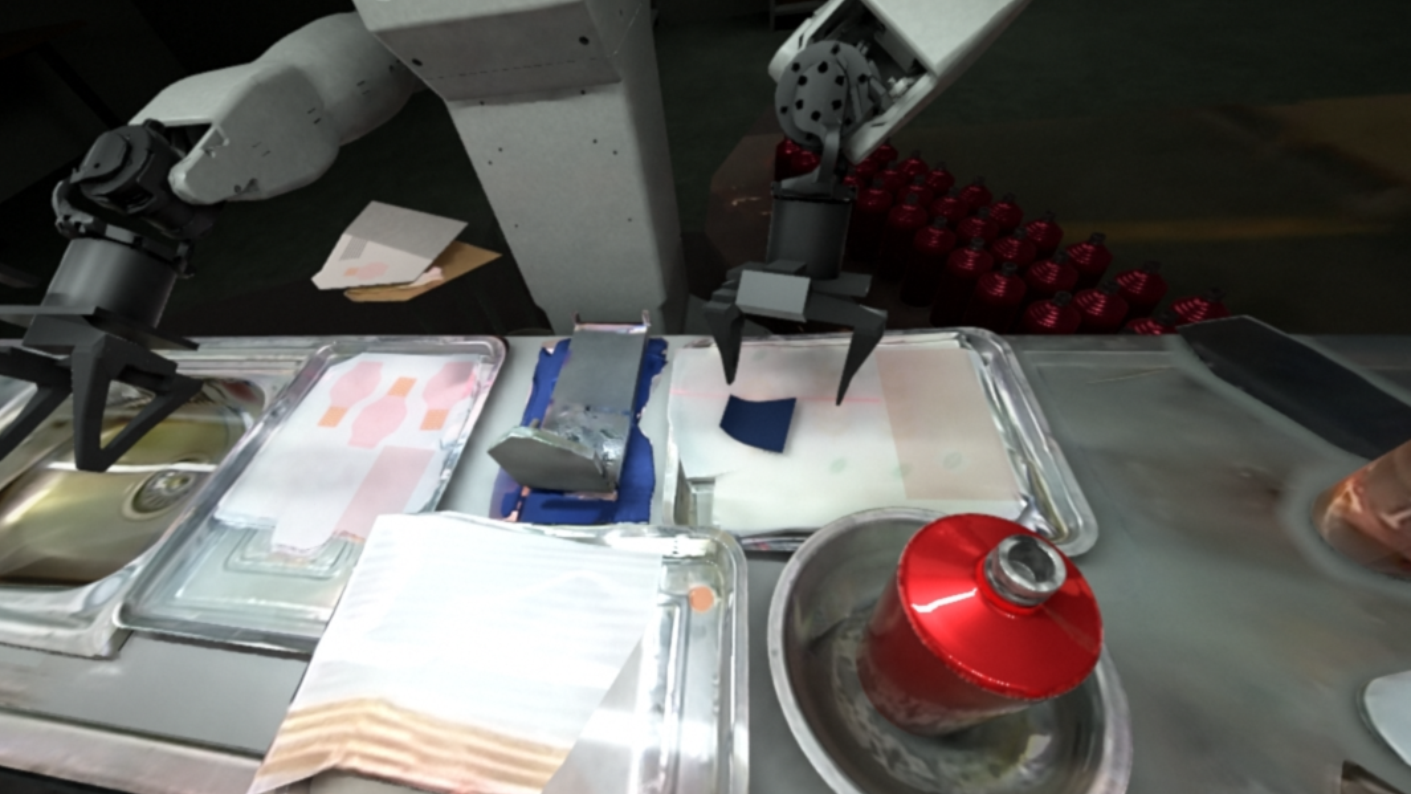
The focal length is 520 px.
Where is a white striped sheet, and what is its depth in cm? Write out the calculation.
Position in the image: (420, 678)
Opposite edges: (329, 616), (580, 735)
Apparent size = √((580 − 329)² + (735 − 616)²) = 278 px
Physical size ≈ 20.6 cm
Distance from the camera = focal length × physical size ÷ apparent size = 520 × 20.6 ÷ 278 = 38.5 cm
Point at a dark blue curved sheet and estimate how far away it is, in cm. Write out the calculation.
Position in the image: (746, 415)
Opposite edges: (724, 410), (789, 426)
Apparent size = √((789 − 724)² + (426 − 410)²) = 67 px
Physical size ≈ 6.4 cm
Distance from the camera = focal length × physical size ÷ apparent size = 520 × 6.4 ÷ 67 = 49.7 cm
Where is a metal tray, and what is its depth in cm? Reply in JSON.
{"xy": [268, 582], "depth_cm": 49.5}
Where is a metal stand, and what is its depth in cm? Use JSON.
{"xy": [580, 402], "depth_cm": 56.8}
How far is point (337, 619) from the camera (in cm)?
38.5
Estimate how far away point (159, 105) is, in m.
0.425
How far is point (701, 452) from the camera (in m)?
0.500
